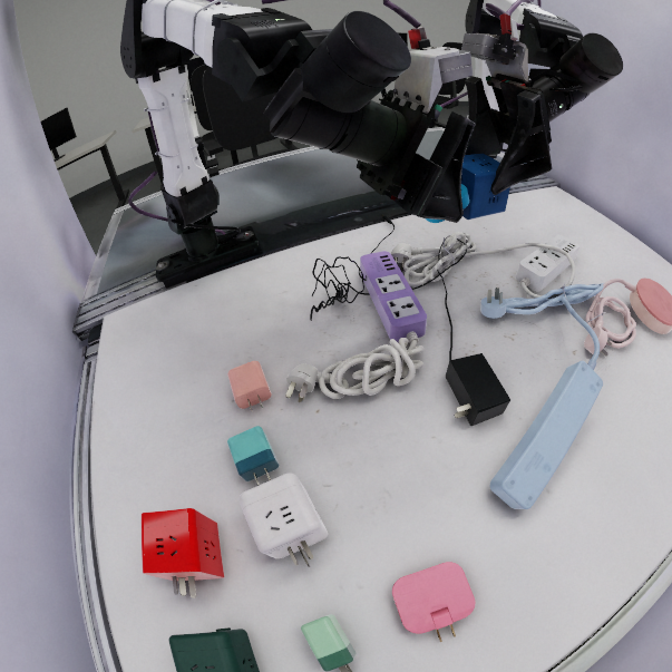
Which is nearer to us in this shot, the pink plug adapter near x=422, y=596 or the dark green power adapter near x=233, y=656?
dark green power adapter
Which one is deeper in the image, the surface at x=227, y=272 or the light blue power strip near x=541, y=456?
surface at x=227, y=272
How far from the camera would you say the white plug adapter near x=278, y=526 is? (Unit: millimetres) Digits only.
257
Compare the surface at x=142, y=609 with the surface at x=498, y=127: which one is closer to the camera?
surface at x=142, y=609
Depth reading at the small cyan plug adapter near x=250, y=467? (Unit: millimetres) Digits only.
328
